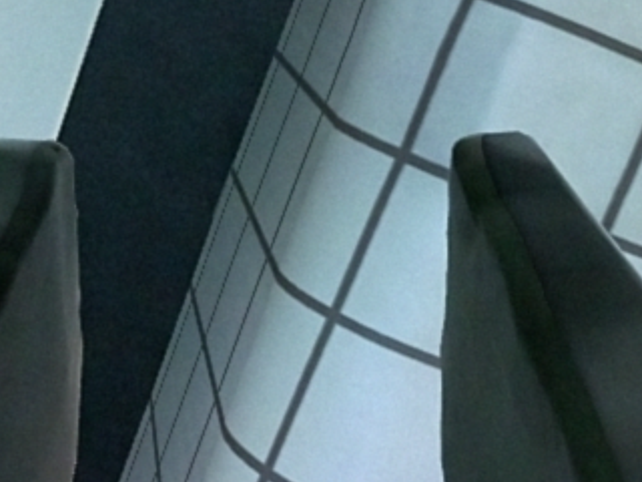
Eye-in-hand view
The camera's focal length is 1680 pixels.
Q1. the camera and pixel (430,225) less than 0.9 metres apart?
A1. yes

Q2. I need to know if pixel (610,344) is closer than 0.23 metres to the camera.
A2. yes

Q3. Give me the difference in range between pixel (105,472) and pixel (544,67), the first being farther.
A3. 0.786 metres

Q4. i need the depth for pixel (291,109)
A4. 0.449 metres

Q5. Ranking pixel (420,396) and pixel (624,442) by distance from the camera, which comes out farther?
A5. pixel (420,396)

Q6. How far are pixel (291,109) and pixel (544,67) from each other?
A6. 0.106 metres

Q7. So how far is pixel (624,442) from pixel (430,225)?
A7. 0.280 metres

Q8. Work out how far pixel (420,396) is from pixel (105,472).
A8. 0.801 metres

